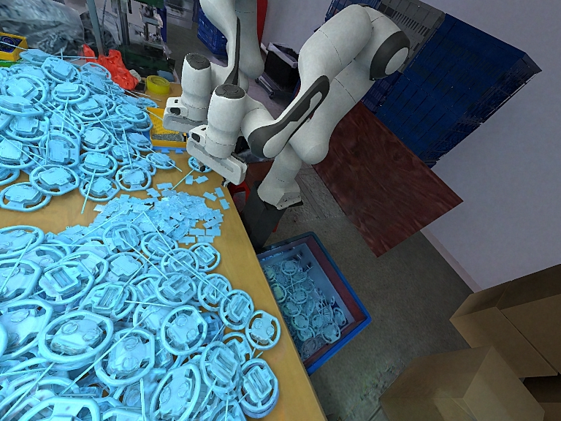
### Let me know the depth of the spot at pixel (96, 368). Give it in millimeters.
403 millimetres

### Quick check: how far is the spot at pixel (207, 287) from the light blue steering wheel at (259, 333) (millimeters)?
200 millimetres

### Depth estimate for the light blue steering wheel at (259, 333), please. Give it in millimeters.
630 millimetres

### How much extra distance from the camera does the spot at pixel (444, 112) have compared with the spot at pixel (199, 297) (millimeters)?
1015 millimetres

### Tell me: the spot at pixel (292, 182) or the spot at pixel (88, 273), which is nearer the camera?
The spot at pixel (88, 273)

### If you stretched a string from the spot at pixel (199, 297) straight to the spot at pixel (96, 368), how long would it be (millimeters)?
239 millimetres

